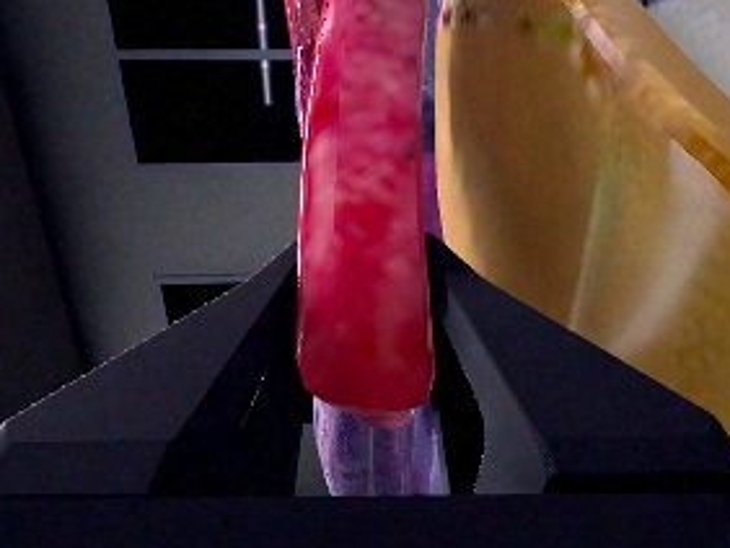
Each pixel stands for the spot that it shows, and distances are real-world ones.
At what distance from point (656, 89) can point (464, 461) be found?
89mm

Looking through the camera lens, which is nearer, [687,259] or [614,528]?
[614,528]

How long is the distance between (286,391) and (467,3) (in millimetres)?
191

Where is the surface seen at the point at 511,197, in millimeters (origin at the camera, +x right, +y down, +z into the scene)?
(56, -30, 172)

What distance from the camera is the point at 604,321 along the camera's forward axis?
0.13 metres

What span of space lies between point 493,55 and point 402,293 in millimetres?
135

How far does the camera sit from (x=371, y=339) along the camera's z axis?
8.0 cm

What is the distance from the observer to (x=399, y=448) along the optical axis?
66.6cm

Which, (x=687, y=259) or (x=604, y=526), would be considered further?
(x=687, y=259)

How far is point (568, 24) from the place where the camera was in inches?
4.70

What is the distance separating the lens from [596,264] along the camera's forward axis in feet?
0.42

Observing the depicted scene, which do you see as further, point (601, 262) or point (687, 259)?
point (601, 262)

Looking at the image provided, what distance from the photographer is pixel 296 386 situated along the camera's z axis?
0.331ft

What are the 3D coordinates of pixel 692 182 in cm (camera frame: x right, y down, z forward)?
(6.8, -2.0, 9.4)

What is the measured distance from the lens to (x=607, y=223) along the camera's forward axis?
0.12 metres

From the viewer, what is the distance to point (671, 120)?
9.5cm

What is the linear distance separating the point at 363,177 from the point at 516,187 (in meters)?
0.10
